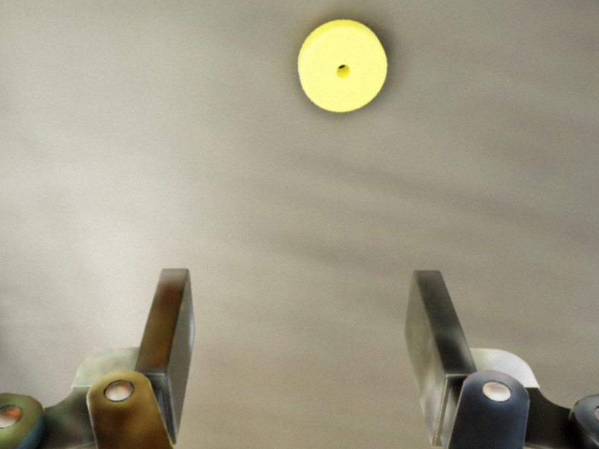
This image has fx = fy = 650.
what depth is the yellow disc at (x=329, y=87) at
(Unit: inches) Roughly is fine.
10 inches
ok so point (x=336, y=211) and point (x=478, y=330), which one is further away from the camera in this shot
point (x=478, y=330)
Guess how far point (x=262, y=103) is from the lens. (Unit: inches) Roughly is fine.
11 inches
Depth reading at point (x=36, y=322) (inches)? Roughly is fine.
13 inches
